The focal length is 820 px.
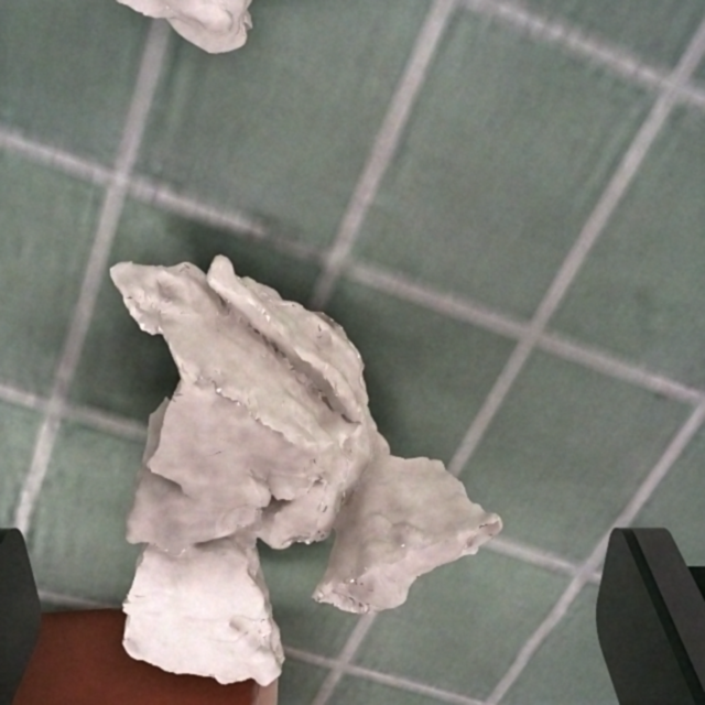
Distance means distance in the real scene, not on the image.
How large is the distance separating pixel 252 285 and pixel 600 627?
75 millimetres

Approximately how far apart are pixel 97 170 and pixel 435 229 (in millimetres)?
57

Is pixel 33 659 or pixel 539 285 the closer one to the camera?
pixel 539 285

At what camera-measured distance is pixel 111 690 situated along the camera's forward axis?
0.541 ft

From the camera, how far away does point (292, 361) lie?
133mm

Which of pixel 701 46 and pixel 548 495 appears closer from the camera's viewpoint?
pixel 701 46

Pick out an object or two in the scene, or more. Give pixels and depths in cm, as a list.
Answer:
- crumpled tissue [239, 349]: 12.6 cm

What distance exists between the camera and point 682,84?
0.425 feet

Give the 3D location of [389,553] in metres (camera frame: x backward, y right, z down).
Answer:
(-0.128, 0.006, 0.031)

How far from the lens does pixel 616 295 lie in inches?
5.81

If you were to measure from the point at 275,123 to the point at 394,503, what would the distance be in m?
0.065

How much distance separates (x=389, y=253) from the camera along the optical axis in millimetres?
144

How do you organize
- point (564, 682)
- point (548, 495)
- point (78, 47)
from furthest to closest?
1. point (564, 682)
2. point (548, 495)
3. point (78, 47)

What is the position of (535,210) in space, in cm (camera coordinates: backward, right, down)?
(-14.0, 3.1, -2.4)

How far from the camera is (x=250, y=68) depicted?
0.128 meters

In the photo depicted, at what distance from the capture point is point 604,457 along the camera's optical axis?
0.165 metres

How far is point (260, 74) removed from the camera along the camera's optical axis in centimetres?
12.9

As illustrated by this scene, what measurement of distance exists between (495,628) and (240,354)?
10.2cm
